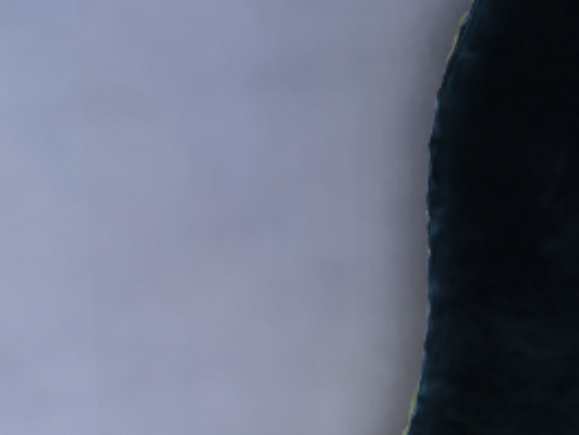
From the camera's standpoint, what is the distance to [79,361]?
33.7 cm

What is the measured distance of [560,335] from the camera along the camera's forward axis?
0.995 feet

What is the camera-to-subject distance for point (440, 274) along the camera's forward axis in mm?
306

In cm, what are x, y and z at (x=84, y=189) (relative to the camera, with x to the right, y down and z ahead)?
(-3.5, -0.5, 33.2)

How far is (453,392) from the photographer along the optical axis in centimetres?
30.7

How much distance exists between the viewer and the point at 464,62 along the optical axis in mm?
300

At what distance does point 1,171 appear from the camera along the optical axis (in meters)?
0.33

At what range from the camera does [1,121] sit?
332mm

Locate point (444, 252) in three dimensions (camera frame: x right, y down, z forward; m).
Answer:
(0.025, 0.006, 0.305)

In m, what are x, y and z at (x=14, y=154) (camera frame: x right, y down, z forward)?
(-0.046, -0.011, 0.333)

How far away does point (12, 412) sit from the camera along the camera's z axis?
1.115ft

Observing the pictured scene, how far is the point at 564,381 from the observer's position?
0.998ft
